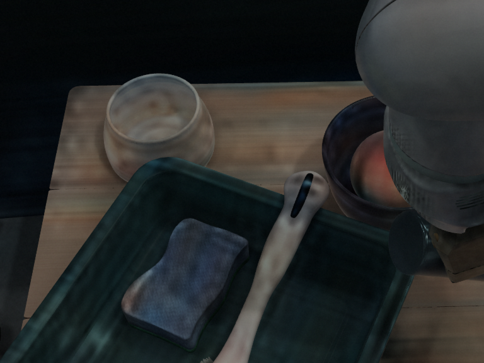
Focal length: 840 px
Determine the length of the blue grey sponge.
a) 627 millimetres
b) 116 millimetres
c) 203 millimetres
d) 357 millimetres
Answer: b) 116 millimetres
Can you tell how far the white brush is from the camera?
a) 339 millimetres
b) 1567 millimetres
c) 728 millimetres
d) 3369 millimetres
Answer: c) 728 millimetres
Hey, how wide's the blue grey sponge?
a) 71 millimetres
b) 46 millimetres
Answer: a) 71 millimetres
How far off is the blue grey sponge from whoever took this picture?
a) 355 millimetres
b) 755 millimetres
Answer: b) 755 millimetres
